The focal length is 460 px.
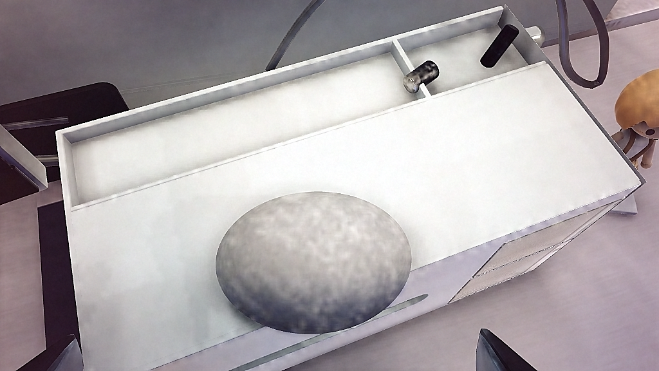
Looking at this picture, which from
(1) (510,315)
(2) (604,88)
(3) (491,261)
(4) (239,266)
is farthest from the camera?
(2) (604,88)

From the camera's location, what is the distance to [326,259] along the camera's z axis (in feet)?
0.450

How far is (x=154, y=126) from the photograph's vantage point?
0.710ft

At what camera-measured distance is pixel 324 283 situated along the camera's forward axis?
5.40 inches

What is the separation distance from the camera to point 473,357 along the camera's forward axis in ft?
0.906

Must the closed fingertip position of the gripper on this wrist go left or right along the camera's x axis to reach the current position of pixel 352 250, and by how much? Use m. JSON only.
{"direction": "right", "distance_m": 0.018}

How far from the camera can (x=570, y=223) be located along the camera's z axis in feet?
0.693

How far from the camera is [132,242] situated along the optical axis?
0.593 feet

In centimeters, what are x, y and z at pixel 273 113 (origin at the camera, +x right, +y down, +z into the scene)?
(-2.7, -3.4, 22.0)

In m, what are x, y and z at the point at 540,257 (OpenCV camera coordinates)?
(0.123, 0.042, 0.267)

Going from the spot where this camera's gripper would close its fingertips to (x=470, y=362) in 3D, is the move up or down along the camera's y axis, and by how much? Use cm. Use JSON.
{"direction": "down", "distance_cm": 6.7}

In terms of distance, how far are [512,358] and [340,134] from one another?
132 mm

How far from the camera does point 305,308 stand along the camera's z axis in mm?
140

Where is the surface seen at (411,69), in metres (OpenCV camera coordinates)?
(0.040, -0.056, 0.223)

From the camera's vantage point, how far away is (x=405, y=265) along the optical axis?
0.491 ft

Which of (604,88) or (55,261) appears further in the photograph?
(604,88)

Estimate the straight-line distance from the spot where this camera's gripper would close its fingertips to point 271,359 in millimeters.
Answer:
138

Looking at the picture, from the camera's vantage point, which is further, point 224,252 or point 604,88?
point 604,88

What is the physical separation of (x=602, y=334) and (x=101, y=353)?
27.8 centimetres

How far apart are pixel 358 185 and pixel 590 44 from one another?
12.51 inches

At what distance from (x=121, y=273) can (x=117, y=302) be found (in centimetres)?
1.1

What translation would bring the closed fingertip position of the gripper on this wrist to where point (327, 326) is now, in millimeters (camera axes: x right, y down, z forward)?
(10, 7, 44)

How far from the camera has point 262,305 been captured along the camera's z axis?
0.143 m

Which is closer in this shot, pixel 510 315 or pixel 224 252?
pixel 224 252

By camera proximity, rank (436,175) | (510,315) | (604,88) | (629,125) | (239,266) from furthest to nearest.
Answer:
(604,88)
(510,315)
(629,125)
(436,175)
(239,266)

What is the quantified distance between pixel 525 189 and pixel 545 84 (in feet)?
0.198

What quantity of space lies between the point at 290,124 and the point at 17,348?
0.221m
